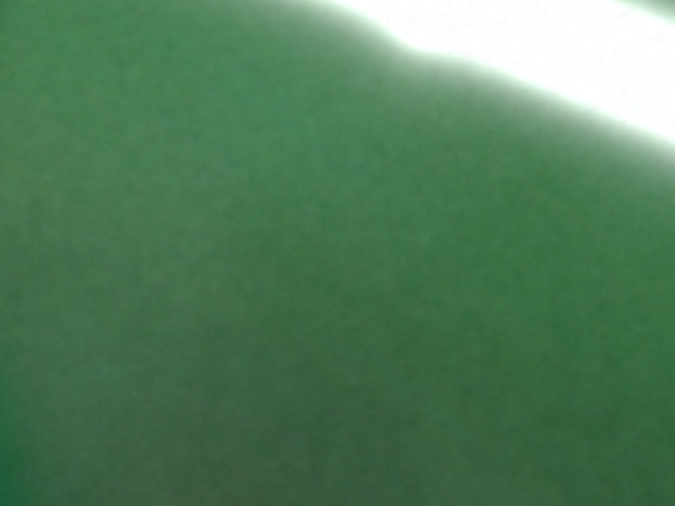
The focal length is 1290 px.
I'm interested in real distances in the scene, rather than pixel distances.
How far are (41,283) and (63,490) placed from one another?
3.3 cm

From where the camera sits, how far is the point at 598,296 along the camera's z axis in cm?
19.1

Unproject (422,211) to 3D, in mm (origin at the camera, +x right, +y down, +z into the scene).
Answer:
(13, -6, 194)

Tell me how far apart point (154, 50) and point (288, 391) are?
0.184 ft

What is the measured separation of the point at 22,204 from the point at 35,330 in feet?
0.065

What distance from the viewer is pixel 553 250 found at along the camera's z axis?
192 millimetres

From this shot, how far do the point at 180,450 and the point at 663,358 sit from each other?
2.94 inches

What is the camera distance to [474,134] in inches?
7.58

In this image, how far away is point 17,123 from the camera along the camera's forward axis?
202 millimetres

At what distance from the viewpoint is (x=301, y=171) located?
19.6cm

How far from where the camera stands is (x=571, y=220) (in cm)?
19.1

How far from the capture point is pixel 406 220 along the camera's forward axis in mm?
194

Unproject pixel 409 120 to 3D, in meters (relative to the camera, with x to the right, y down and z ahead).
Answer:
(0.011, -0.020, 0.194)

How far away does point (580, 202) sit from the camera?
191 mm

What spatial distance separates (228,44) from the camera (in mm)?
197

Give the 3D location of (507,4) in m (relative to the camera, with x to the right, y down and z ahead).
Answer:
(0.025, -0.037, 0.191)

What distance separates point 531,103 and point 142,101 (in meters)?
0.059

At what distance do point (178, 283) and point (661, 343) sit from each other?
0.073 m
